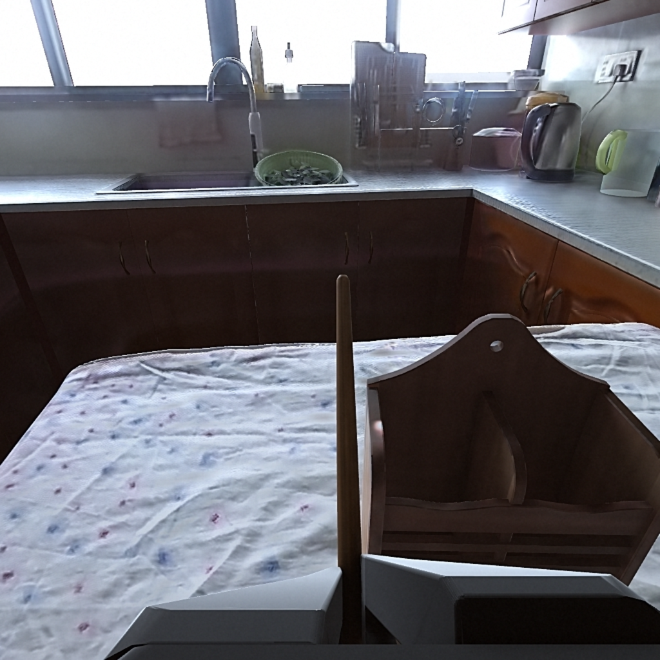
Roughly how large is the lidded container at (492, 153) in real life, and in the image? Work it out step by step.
True size ≈ 18.5 cm
Opposite edges: (493, 171), (497, 121)
Size in pixels = √((497 − 493)² + (171 − 121)²) = 50 px
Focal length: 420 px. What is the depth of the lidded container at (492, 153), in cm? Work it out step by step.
Depth = focal length × true size ÷ size in pixels = 420 × 18.5 ÷ 50 = 155.4 cm
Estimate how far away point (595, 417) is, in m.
0.246
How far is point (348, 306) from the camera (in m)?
0.121
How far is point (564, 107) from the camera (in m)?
1.309
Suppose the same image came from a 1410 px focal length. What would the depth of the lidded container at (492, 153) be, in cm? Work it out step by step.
Depth = focal length × true size ÷ size in pixels = 1410 × 18.5 ÷ 50 = 521.7 cm
